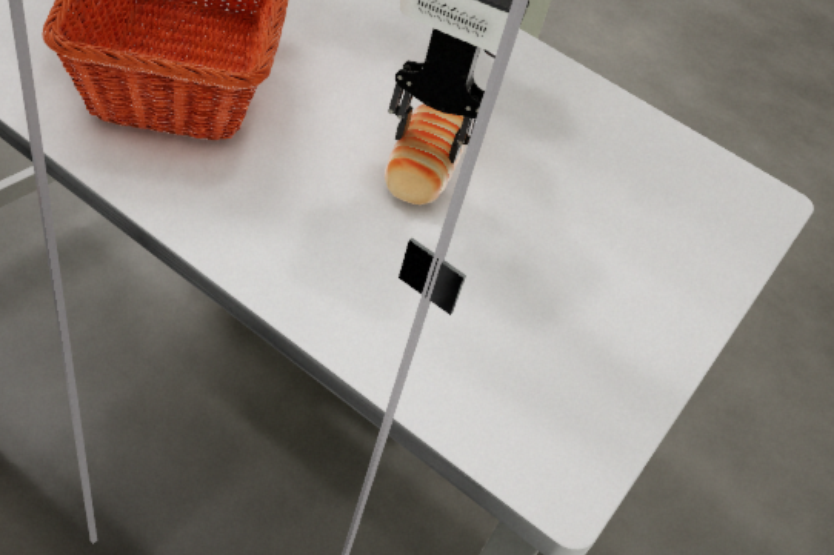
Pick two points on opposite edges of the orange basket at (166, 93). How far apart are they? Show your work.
Real size ≈ 19.7 cm
Opposite edges: (45, 41), (279, 41)
Apparent size = 279 − 45 = 234 px
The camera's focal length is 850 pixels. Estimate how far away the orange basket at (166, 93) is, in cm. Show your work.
Depth = focal length × real size ÷ apparent size = 850 × 19.7 ÷ 234 = 71.6 cm
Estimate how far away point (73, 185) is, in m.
0.76
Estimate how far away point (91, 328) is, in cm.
154.0
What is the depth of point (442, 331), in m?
0.73
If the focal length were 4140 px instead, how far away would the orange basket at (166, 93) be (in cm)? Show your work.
Depth = focal length × real size ÷ apparent size = 4140 × 19.7 ÷ 234 = 348.5 cm
